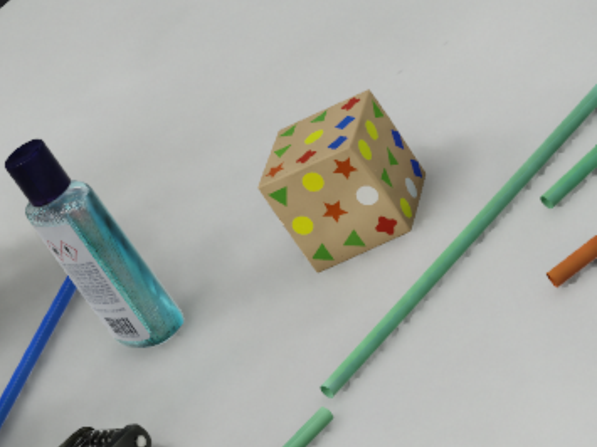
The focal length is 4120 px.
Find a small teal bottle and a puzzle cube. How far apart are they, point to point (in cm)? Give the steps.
Small teal bottle: at (125, 311), depth ≈ 200.8 cm
Puzzle cube: at (322, 160), depth ≈ 193.6 cm
Offset across the image ≈ 11.4 cm
Depth offset = 200.8 - 193.6 = 7.2 cm
Total distance = √(offset across the image² + depth offset²) = √(11.4² + 7.2²) = 13.5 cm
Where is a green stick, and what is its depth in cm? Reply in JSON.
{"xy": [557, 138], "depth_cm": 191.9}
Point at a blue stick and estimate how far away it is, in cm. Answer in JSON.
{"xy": [26, 370], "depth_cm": 207.6}
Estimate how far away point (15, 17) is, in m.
2.543
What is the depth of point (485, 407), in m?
1.760
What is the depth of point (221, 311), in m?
2.004
